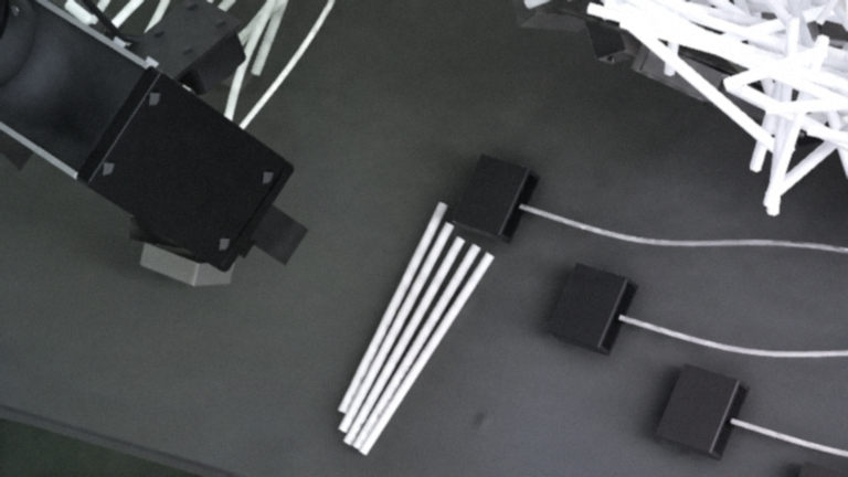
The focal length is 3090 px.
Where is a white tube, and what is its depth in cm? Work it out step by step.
Position in the image: (368, 383)
Edge pixels: (342, 430), (449, 224)
Span in pixels = √((449 - 342)² + (430 - 224)²) = 232 px
True span ≈ 9.2 cm
Distance from the camera = focal length · true span / span in pixels = 3090 · 9.2 / 232 = 122.5 cm
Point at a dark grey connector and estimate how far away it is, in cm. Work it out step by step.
Position in the image: (484, 201)
Edge pixels: (479, 234), (512, 162)
Span in pixels = √((512 - 479)² + (234 - 162)²) = 79 px
True span ≈ 3.1 cm
Distance from the camera = focal length · true span / span in pixels = 3090 · 3.1 / 79 = 121.3 cm
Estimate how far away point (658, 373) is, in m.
1.15
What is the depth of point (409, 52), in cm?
126.7
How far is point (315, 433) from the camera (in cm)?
122.2
